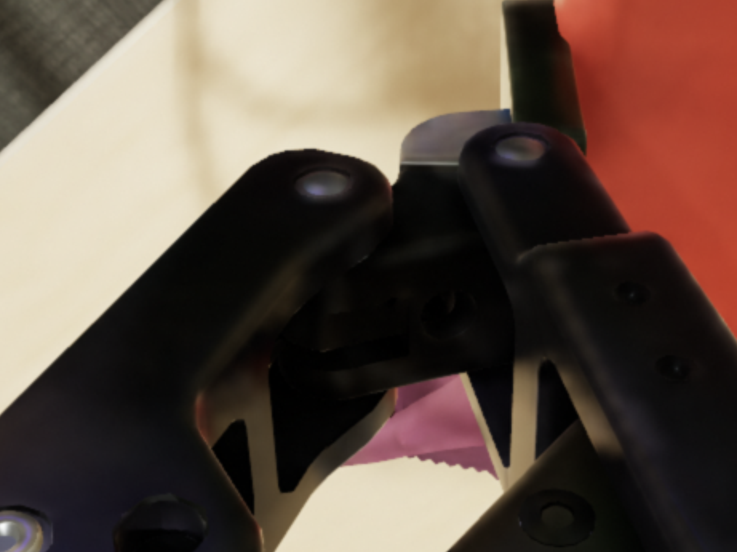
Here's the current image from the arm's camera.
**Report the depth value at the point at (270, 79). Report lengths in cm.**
32.5

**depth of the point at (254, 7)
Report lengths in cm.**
31.7

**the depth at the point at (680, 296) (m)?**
0.095

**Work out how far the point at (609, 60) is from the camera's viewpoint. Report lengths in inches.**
5.8

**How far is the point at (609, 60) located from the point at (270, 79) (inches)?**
7.4

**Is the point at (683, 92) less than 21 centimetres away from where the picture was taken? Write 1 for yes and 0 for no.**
1

